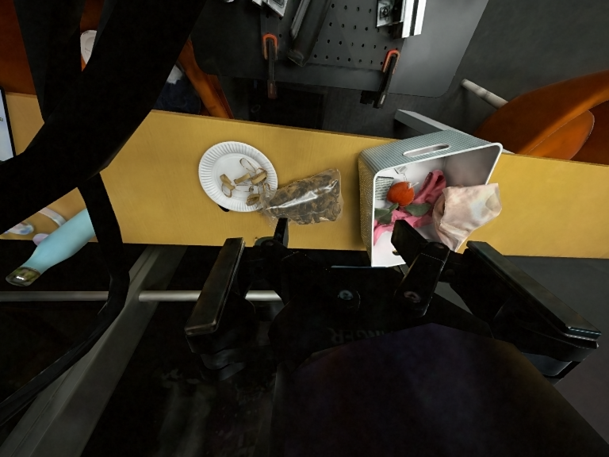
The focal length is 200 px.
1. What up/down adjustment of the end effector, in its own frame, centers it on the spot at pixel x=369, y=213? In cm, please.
The up/down move of the end effector in its own frame that lines it up with the spot at pixel x=369, y=213 is 15.3 cm down.
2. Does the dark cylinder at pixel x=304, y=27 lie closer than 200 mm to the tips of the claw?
No
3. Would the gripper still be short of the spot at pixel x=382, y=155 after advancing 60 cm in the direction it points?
No
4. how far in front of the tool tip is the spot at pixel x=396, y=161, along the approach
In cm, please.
33.8 cm along the approach axis.
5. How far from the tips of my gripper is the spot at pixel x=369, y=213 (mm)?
About 435 mm.
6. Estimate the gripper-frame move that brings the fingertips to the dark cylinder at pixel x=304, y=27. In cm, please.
It's 3.5 cm to the left, 23.6 cm up and 34.6 cm forward in the gripper's frame.
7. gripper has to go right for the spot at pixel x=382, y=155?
Yes
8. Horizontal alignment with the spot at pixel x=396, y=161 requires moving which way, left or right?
Pretty sure it's right.
